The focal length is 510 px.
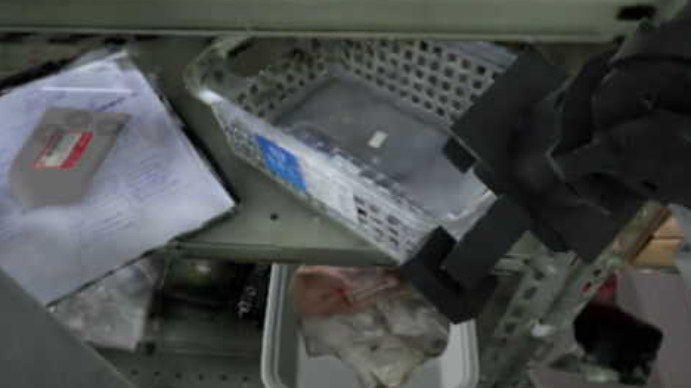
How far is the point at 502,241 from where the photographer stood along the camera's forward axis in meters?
0.245

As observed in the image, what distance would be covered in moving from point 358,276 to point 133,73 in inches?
14.50

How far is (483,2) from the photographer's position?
0.252 m

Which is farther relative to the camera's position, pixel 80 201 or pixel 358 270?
pixel 358 270

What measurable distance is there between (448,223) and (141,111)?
1.272 ft

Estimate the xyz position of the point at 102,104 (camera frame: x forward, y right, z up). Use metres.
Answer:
(0.573, -0.271, 0.101)

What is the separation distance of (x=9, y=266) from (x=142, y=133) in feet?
0.579

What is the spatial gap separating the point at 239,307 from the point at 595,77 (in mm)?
577

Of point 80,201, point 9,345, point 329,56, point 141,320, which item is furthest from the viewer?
point 141,320

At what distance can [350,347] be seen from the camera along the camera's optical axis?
2.010ft

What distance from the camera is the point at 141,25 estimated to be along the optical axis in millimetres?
280

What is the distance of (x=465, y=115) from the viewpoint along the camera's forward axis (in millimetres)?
266

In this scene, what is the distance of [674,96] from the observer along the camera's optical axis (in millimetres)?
132

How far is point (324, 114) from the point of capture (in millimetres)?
560

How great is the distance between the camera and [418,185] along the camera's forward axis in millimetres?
491

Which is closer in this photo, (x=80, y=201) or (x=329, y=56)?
(x=80, y=201)

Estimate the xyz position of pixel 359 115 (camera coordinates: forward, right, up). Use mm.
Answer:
(556, 15, 86)
